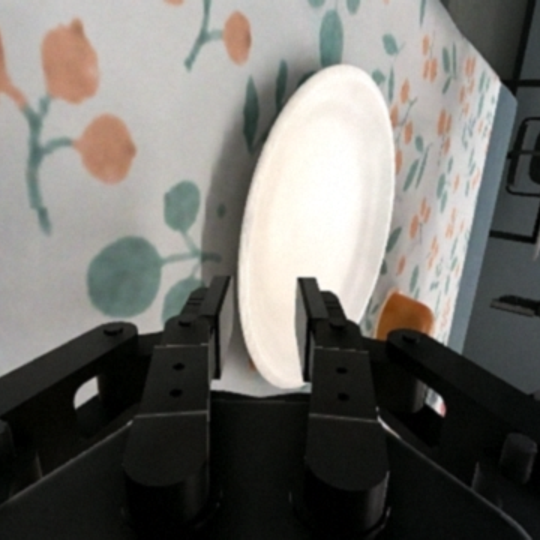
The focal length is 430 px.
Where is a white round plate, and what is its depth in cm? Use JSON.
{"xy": [342, 210], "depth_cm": 31.6}
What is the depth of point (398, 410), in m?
0.115
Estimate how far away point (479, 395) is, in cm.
9.1
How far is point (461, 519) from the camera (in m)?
0.064
